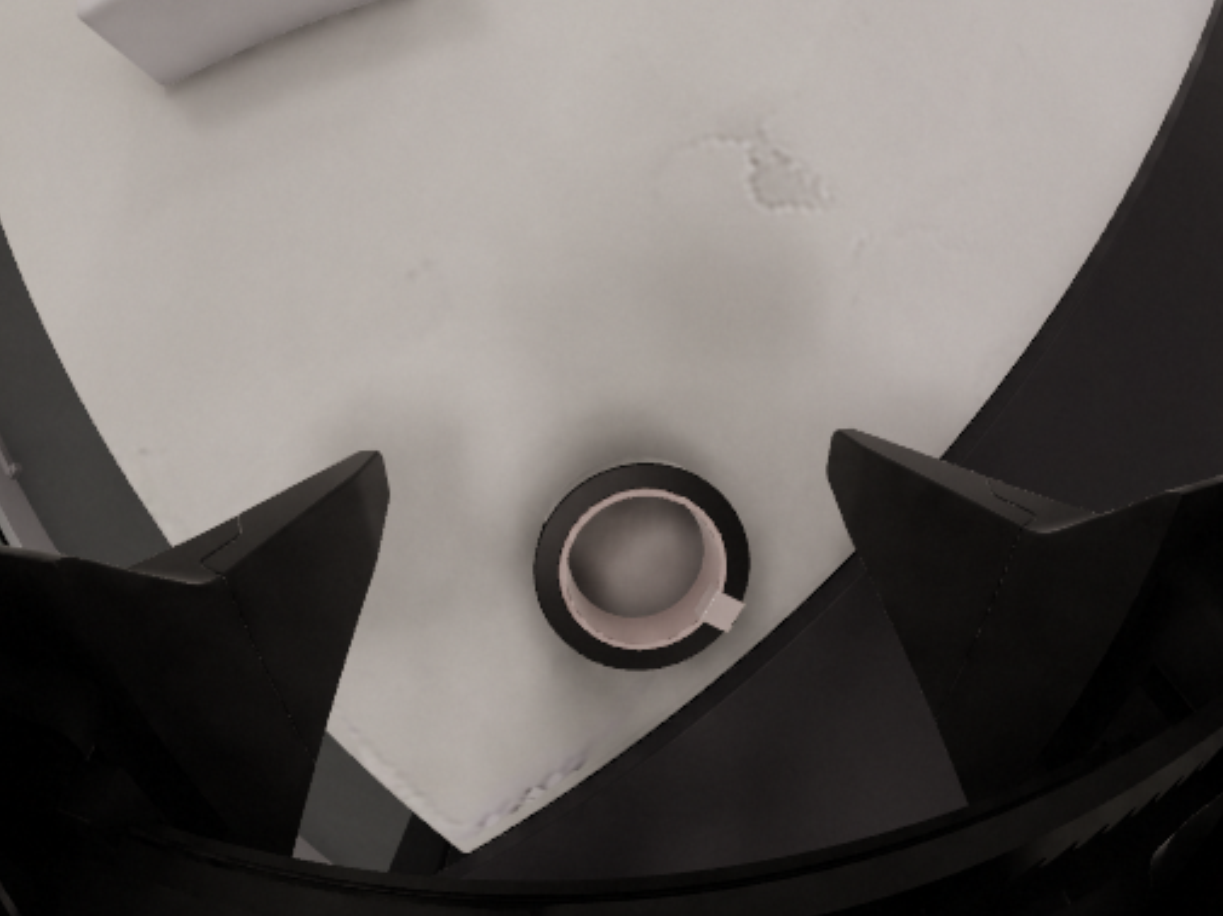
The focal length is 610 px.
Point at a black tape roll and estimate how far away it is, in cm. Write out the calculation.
Position in the image: (558, 602)
Edge pixels: (535, 549), (748, 579)
Size in pixels = √((748 - 535)² + (579 - 549)²) = 215 px
Physical size ≈ 5.4 cm
Distance from the camera = focal length × physical size / size in pixels = 610 × 5.4 / 215 = 15.3 cm
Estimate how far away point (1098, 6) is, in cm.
16.9
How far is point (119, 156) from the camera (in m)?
0.17
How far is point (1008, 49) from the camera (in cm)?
16.8
